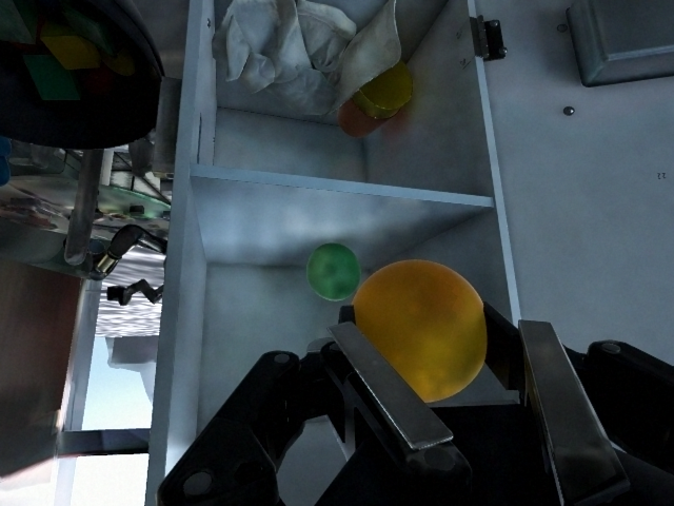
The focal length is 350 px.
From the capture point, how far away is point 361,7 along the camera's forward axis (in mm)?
383

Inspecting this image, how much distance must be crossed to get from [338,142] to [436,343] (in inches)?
19.66

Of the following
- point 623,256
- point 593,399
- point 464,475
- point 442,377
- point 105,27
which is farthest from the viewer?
point 623,256

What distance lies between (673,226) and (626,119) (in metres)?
0.097

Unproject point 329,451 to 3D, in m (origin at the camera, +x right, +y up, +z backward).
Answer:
(-0.008, -0.194, -0.347)

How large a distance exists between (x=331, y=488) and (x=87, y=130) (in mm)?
371

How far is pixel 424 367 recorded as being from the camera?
0.138 metres

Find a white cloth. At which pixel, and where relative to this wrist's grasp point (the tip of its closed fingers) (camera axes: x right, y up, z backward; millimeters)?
[314,44], offset (-62, 268, -232)

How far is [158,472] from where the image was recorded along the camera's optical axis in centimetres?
18.4

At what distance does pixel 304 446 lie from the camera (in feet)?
1.203

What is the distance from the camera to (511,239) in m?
0.296

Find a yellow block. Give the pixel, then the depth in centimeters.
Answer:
(80, 49), 27.1 centimeters

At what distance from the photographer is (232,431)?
8.5cm

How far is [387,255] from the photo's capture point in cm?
46.1

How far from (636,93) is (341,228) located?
0.920 ft

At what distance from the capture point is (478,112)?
32.2 cm

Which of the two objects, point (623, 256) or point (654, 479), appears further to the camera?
point (623, 256)

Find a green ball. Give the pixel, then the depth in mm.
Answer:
(333, 277), 364 mm

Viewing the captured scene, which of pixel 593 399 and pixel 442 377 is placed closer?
pixel 593 399

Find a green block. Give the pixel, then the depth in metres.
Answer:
(53,84), 0.291 metres

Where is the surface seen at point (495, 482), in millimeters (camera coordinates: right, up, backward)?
(32, -46, -71)
